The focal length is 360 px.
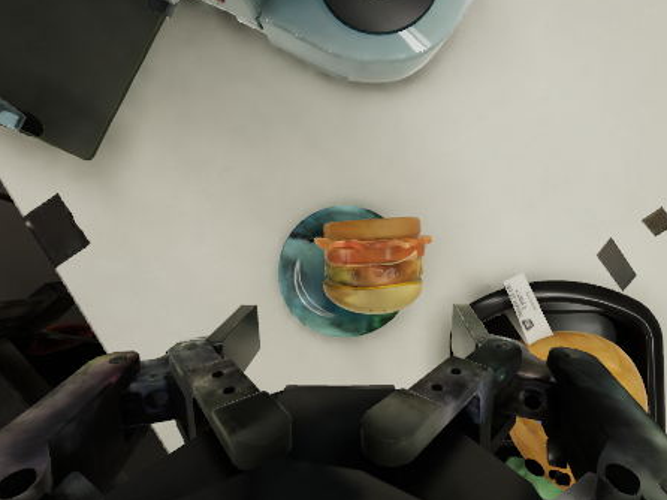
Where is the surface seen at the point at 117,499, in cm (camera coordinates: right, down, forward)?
(-3.8, 4.4, 7.1)

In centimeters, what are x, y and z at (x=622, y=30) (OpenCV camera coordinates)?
(23.8, -18.0, 26.3)

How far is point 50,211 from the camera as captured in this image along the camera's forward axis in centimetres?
32.6

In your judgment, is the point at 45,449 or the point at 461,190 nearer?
the point at 45,449

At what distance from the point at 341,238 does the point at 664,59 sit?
30.6 centimetres

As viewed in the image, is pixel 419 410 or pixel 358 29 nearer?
pixel 419 410

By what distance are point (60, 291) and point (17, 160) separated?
11.4cm

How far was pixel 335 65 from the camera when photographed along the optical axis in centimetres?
26.8

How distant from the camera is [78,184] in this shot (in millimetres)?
324

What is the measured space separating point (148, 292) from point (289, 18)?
0.235m

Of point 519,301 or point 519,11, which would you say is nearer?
point 519,301

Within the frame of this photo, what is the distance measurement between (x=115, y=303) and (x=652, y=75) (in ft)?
1.551

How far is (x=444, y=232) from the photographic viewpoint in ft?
0.923

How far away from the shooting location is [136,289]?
1.035 feet

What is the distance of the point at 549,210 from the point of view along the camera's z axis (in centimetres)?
27.0

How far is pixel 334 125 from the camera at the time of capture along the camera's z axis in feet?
0.969

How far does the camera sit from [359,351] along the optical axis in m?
0.290

